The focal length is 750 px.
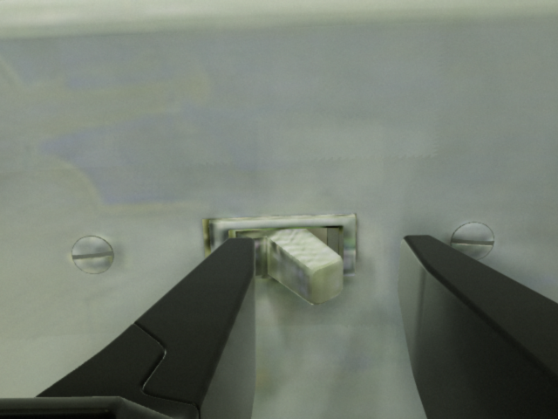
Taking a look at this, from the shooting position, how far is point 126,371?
2.70 inches

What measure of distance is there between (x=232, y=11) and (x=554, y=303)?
58 millimetres

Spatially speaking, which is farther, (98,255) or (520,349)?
(98,255)

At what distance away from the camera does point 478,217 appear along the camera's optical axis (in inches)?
4.74

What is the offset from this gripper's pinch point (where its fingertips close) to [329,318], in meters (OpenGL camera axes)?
(0.001, -0.009, -0.012)

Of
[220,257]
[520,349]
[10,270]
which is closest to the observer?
[520,349]

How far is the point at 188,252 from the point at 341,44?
0.042 metres

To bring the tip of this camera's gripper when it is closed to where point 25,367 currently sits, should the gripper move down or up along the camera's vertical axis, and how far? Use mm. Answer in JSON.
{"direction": "down", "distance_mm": 18}

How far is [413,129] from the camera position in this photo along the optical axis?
0.114 m

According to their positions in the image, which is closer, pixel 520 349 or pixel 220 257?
pixel 520 349

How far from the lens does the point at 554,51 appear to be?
108 mm

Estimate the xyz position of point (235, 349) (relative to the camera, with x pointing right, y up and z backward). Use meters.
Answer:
(-0.005, -0.016, -0.083)

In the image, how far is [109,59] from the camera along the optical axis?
0.108 metres

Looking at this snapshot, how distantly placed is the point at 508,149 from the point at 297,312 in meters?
0.043

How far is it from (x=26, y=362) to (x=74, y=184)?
0.112 feet

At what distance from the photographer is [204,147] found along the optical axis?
0.115m

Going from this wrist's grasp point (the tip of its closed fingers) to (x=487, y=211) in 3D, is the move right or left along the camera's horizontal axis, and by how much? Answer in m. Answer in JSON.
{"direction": "right", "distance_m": 0.026}

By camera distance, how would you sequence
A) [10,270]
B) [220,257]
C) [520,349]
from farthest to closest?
[10,270] > [220,257] > [520,349]

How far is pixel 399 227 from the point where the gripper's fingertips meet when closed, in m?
0.015

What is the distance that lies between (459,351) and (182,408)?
3.9 cm

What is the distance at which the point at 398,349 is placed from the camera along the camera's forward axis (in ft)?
0.424

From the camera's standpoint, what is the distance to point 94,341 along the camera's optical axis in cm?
12.8

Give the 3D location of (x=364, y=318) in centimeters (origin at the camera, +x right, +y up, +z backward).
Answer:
(1.5, -1.8, -12.8)

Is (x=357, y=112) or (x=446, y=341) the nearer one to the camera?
(x=446, y=341)

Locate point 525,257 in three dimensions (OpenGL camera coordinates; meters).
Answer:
(0.040, -0.008, -0.123)

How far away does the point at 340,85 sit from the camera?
0.363 ft

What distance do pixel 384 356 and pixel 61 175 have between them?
0.062 m
